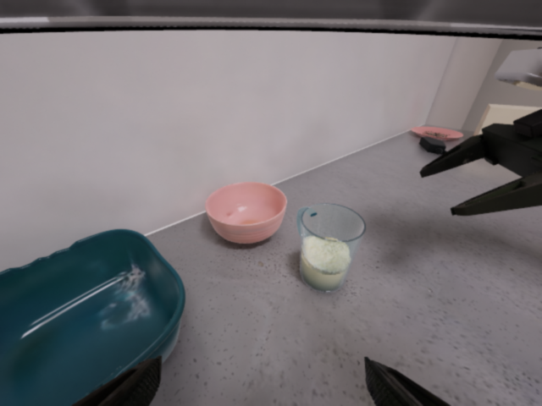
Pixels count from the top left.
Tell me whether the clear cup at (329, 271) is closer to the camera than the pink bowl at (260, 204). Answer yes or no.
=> Yes.
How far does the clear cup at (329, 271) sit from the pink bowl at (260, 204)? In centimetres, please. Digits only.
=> 22.7
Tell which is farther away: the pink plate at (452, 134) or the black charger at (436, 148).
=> pink plate
